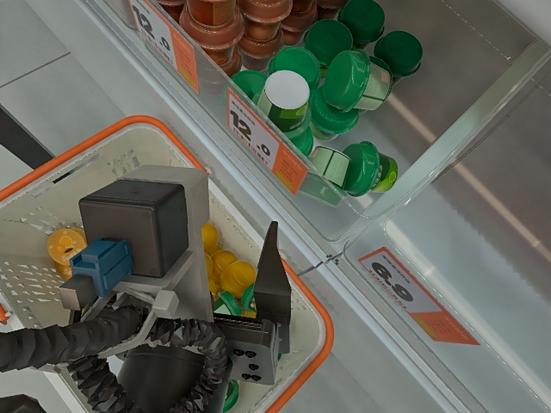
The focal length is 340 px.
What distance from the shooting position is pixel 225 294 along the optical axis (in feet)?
1.893

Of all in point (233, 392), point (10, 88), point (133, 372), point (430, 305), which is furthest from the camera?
point (10, 88)

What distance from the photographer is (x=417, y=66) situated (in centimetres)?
40.1

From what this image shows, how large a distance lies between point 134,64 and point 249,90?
25.1 centimetres

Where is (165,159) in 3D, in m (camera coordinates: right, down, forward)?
(-0.201, -0.086, 0.617)

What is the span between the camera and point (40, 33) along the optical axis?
0.847 metres

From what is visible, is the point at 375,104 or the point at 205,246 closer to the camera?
the point at 375,104

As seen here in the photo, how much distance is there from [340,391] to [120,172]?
0.621 m

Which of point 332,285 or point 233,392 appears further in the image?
point 233,392

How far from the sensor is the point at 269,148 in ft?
1.007

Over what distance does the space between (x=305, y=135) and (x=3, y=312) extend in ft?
1.483

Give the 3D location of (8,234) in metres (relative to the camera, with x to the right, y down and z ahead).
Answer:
(-0.417, 0.044, 0.524)

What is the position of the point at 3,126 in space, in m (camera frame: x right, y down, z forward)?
(-0.434, -0.128, 0.535)

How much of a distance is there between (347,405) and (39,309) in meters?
0.597

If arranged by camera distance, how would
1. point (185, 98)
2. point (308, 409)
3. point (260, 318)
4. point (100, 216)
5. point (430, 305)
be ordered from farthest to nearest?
point (308, 409), point (185, 98), point (430, 305), point (260, 318), point (100, 216)

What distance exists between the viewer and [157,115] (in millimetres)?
591

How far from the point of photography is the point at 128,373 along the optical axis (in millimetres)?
160

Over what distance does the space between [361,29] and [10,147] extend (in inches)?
23.42

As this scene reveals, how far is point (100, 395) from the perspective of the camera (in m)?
0.105

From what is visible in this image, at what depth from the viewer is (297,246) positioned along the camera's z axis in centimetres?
44.7

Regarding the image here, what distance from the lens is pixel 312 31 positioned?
0.376 metres

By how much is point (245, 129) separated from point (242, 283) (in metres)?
0.322

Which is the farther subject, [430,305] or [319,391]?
[319,391]
